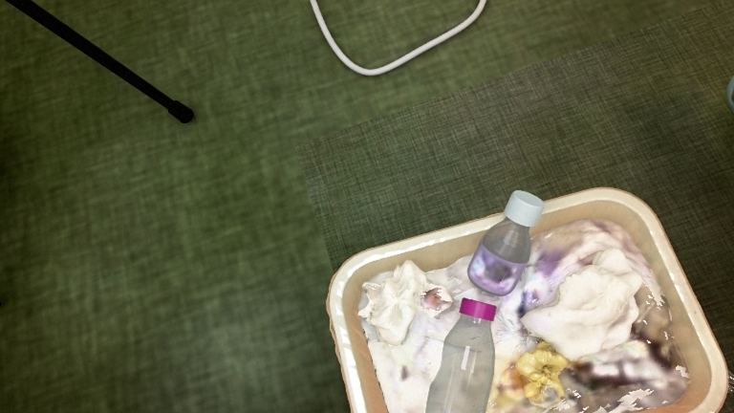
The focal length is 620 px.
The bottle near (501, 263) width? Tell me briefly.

4.7 cm, roughly.

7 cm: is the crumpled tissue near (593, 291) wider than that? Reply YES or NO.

YES

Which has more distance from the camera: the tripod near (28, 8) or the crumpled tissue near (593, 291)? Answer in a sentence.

I think the tripod.

